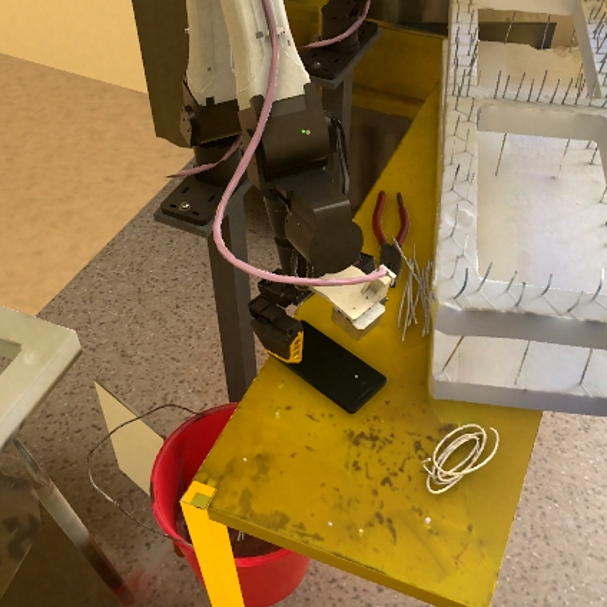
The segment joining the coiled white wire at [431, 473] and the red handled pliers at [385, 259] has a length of three hundred thirty-seven millimetres.
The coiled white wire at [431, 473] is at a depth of seven hundred seventy-two millimetres.
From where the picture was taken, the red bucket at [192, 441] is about one thousand one hundred forty-eight millimetres away.
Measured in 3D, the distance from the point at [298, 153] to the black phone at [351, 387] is three hundred three millimetres.
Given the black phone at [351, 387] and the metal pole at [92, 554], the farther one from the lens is the metal pole.
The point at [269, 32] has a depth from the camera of six hundred forty-six millimetres.
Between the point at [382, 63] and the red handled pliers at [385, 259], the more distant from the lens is the point at [382, 63].
